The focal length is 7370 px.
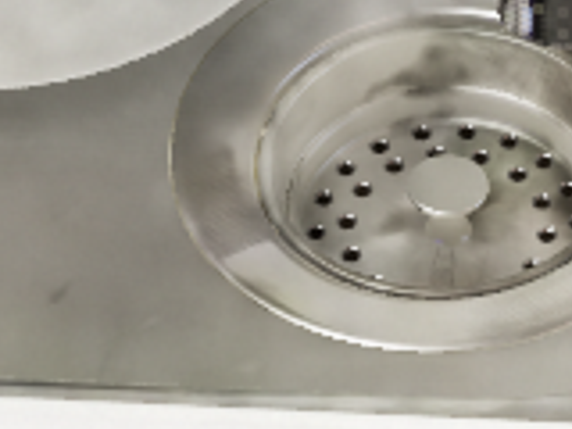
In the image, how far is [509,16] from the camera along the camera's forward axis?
124.8 cm

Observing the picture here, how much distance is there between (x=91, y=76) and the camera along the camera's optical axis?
5.294ft

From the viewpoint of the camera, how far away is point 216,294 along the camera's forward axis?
1.569 metres

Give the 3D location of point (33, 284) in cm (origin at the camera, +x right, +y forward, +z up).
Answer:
(-5.4, 157.3, -1.5)

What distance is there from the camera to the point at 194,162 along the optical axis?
159.5 cm

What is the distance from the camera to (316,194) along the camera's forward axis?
5.326 ft

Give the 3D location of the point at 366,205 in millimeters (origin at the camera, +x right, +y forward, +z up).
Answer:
(18, 1622, 2)

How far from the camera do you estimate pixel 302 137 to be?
162.0 centimetres

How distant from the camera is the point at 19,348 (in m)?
1.561

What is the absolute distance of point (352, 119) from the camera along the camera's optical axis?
1.629 m
